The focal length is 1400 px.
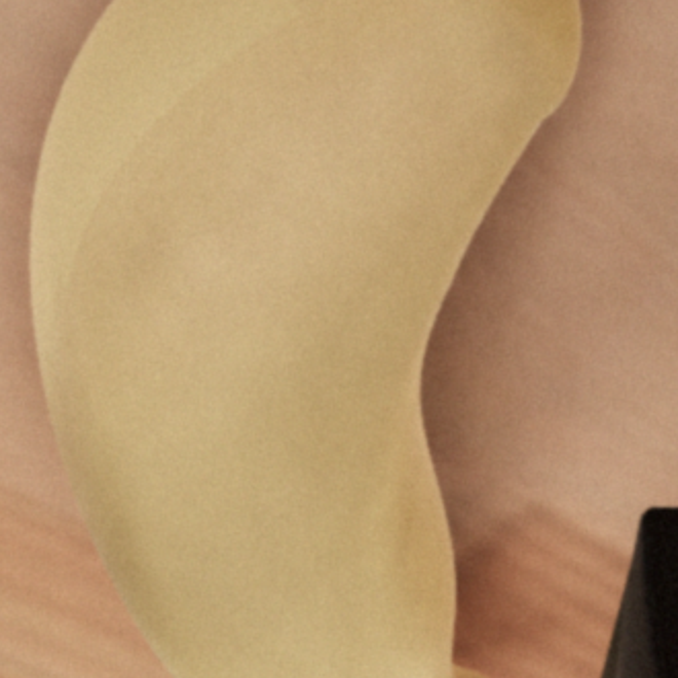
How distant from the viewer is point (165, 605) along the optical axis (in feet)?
0.341

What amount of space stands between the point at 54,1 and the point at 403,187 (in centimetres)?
3.5

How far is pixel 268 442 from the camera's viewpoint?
0.302ft

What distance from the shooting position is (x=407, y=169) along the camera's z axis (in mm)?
81

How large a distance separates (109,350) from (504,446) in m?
0.055

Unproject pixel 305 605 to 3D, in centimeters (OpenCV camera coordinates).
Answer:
(-0.3, 2.0, 10.4)

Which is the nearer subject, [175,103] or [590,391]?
[175,103]

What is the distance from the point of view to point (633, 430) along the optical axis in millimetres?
131

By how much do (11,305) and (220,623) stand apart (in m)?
0.036

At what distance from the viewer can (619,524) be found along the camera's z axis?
0.459 ft

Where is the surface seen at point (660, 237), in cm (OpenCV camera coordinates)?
(2.7, -0.8, 11.6)

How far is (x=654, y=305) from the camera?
0.396 feet

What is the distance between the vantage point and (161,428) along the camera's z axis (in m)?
0.091

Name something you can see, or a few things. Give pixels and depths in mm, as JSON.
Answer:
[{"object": "yellow banana", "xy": [208, 190], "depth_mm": 80}]

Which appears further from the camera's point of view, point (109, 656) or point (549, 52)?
point (109, 656)

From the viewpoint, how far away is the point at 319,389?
9.0 centimetres

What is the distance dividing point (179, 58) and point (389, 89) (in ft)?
0.041

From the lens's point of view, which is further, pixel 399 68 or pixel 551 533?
pixel 551 533
